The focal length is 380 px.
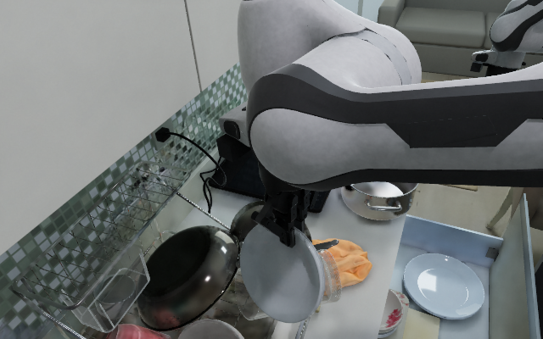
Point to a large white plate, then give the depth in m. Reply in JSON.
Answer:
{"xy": [442, 288], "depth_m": 1.327}

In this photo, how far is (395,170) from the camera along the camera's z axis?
246 mm

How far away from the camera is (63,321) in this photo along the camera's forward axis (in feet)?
2.525

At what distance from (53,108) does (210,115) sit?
85.1 centimetres

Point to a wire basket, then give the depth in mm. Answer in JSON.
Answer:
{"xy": [100, 309], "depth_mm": 605}

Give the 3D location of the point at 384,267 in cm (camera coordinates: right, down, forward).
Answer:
(27.9, 24.2, 94.3)

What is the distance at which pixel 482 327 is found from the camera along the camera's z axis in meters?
1.224

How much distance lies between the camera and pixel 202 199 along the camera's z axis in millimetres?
1170

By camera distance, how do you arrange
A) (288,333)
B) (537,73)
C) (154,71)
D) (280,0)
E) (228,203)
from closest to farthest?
(537,73)
(280,0)
(154,71)
(288,333)
(228,203)

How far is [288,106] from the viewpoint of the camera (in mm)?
259

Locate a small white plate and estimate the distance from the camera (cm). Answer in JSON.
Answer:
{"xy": [293, 283], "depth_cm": 57.1}

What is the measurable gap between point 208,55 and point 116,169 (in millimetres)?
464

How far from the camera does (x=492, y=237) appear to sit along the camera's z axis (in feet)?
4.308

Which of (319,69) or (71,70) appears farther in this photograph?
(71,70)

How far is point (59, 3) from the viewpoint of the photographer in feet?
0.924

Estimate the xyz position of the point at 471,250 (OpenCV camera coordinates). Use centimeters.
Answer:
(72.2, 29.3, 138.2)

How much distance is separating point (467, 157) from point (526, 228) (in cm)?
108.1

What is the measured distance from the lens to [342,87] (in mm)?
256

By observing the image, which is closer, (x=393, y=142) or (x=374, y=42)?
(x=393, y=142)

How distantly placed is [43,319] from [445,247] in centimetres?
128.7
